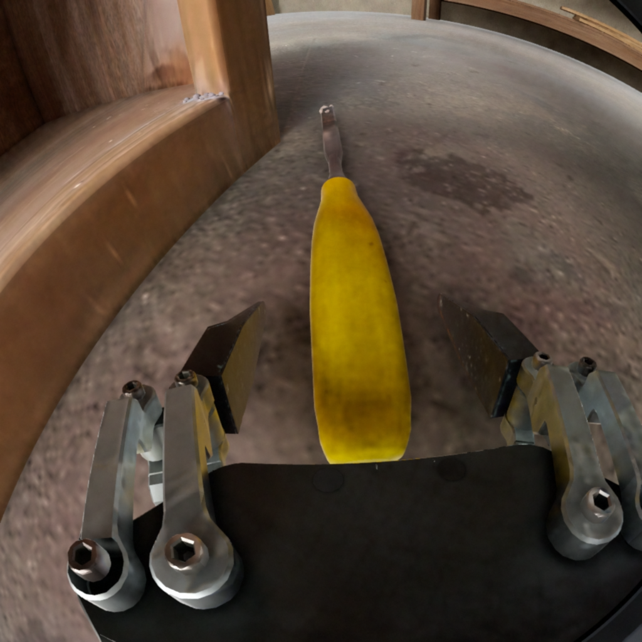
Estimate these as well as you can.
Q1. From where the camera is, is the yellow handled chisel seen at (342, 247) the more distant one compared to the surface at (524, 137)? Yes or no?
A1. no

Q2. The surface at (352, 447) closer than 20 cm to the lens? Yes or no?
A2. yes

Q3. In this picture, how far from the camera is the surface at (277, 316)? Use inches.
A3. The depth is 5.9 in.

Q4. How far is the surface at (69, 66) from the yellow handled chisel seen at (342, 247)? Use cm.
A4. They're about 39.9 cm apart.

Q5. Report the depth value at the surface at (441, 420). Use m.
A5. Its depth is about 0.117 m.

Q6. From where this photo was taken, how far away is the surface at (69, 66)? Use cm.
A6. The surface at (69, 66) sits about 21.2 cm away.

